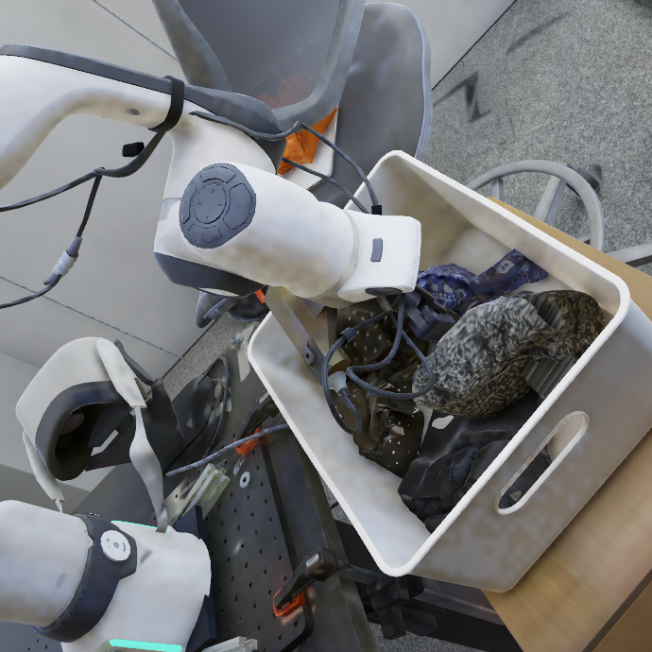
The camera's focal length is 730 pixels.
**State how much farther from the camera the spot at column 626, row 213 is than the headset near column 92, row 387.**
About 0.70 m.

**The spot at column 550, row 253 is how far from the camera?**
0.63 m, roughly.

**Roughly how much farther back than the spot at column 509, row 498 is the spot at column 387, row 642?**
Around 0.91 m, I think.

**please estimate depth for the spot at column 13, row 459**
Its depth is about 2.40 m.

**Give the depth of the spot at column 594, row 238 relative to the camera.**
Depth: 1.30 m.

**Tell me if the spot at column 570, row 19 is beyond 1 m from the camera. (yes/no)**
Yes

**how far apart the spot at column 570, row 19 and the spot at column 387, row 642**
They're about 1.69 m apart.

